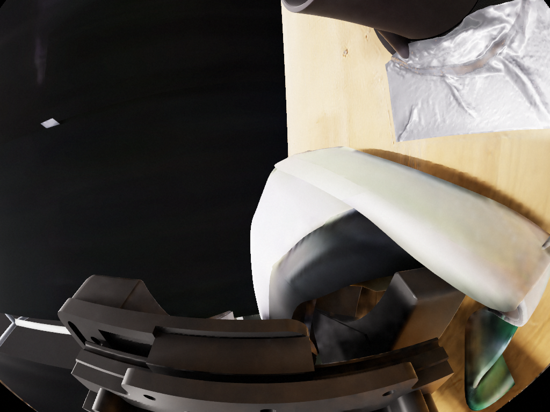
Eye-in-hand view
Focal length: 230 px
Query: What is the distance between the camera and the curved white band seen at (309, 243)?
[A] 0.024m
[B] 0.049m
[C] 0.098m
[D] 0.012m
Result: [C]
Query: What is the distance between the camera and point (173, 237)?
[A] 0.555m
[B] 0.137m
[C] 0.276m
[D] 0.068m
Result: [A]
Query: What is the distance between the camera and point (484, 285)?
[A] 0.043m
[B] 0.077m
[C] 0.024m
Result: [C]
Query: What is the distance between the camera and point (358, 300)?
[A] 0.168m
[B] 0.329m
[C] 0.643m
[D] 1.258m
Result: [A]
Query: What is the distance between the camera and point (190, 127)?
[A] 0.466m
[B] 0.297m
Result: [A]
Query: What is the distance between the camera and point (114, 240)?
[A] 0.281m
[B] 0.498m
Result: [B]
